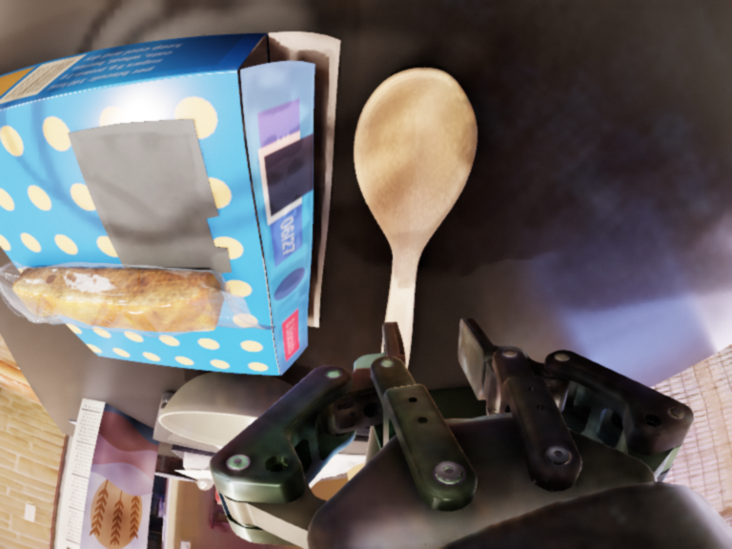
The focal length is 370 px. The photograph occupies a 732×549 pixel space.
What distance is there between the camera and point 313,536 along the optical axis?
6.0 cm

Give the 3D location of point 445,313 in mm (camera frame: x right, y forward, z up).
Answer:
(57, 260, -27)

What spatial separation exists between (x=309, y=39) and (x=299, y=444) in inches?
5.12

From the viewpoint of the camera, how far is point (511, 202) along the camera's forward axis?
0.176 meters

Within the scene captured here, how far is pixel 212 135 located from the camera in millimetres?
95

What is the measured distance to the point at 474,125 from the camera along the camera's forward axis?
0.128 metres

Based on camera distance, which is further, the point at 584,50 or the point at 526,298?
the point at 526,298

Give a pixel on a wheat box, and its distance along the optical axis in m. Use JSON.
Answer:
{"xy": [113, 446], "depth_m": 0.461}

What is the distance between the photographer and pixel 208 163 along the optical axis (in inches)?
4.03

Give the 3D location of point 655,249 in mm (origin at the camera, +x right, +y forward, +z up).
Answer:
(205, 208, 18)

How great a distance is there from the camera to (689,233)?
7.64 inches

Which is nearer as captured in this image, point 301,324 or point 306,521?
point 306,521

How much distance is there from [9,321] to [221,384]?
10.39 inches

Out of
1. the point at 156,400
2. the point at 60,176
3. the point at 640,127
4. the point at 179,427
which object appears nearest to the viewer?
the point at 60,176

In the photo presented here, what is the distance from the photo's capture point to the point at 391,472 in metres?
0.076

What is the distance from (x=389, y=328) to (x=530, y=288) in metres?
0.133

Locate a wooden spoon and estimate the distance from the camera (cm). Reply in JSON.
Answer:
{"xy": [411, 124], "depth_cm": 13.4}

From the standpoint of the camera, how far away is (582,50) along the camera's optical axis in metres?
0.109

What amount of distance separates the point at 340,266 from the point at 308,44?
0.127 m
